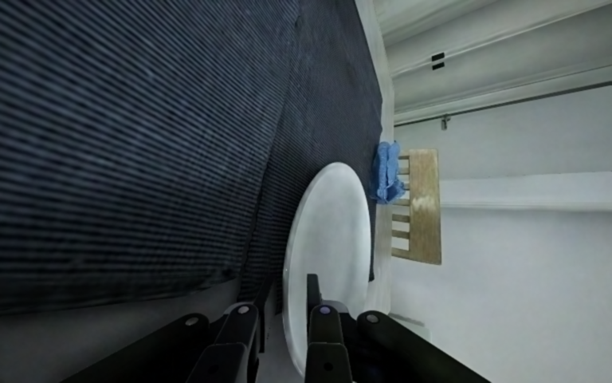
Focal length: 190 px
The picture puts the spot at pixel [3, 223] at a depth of 5.1 cm.
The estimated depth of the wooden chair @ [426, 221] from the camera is 67.6 cm.
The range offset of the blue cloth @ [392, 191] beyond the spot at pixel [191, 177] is 24.0 cm.
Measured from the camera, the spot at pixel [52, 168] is 5.7 cm away.
